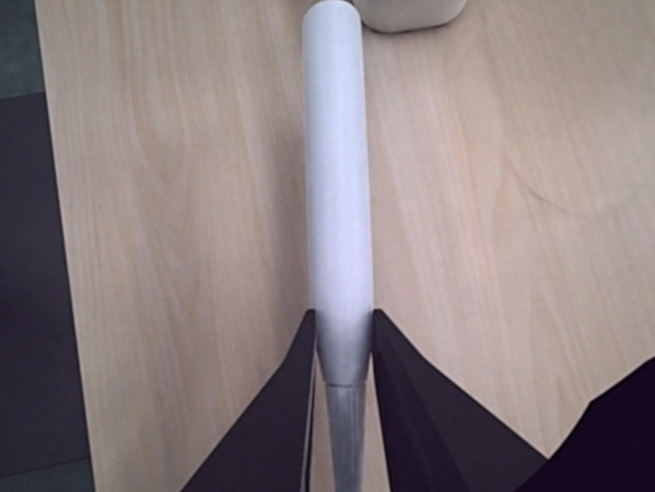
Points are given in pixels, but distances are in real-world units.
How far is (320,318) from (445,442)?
2.51 inches

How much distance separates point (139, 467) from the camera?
0.174 metres

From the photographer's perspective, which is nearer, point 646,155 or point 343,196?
point 343,196

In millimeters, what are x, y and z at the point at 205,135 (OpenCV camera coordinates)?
(-72, -65, 204)

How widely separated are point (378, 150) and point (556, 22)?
14.3 centimetres

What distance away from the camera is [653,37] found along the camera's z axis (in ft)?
0.764

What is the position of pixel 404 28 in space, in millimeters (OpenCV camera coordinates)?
(46, -131, 217)

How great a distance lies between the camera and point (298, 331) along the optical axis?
10.5cm

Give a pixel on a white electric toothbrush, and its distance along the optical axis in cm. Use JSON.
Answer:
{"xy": [325, 138], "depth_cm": 13.0}

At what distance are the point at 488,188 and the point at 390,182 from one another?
0.058 metres

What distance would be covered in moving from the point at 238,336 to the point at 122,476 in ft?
0.301

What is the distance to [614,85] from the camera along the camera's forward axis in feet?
0.741

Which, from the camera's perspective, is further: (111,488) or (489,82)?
(489,82)

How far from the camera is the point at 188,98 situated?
20.7 centimetres

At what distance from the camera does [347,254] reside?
0.400 ft

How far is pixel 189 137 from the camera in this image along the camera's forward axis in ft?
0.667

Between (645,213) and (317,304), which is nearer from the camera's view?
(317,304)

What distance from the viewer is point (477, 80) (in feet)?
0.723
